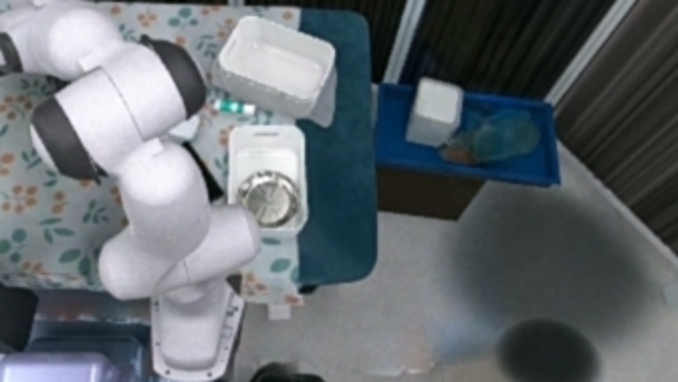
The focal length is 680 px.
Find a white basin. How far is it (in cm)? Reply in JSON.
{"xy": [277, 69], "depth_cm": 163.2}
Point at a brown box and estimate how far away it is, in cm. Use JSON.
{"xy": [442, 203], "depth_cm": 214.6}
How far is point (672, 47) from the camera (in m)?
1.689
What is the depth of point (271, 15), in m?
1.734
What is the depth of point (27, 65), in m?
0.944
